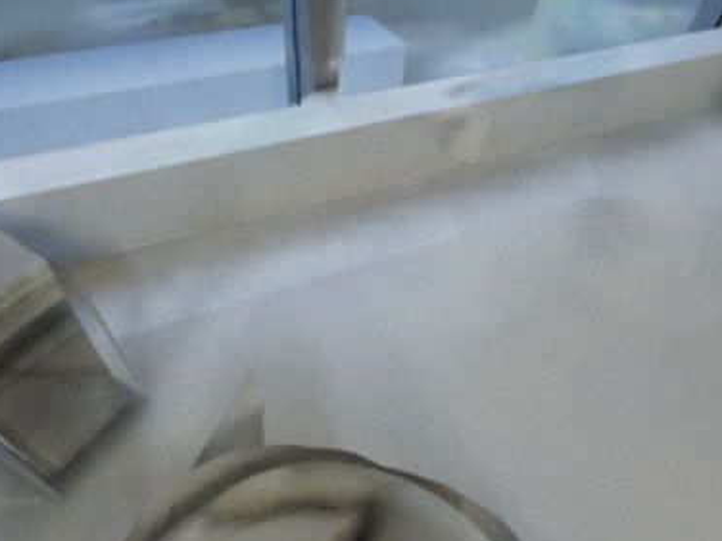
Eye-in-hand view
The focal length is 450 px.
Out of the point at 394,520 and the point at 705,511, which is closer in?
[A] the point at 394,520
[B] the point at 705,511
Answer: [A] the point at 394,520
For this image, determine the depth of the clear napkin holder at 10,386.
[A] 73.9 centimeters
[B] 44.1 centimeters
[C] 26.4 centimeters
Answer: [C] 26.4 centimeters
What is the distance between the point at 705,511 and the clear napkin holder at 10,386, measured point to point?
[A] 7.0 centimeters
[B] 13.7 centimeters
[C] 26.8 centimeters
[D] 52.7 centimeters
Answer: [D] 52.7 centimeters
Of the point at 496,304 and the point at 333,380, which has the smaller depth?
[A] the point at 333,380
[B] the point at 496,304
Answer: [A] the point at 333,380
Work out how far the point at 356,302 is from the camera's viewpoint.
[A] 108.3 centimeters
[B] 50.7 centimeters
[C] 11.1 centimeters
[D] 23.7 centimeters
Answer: [B] 50.7 centimeters
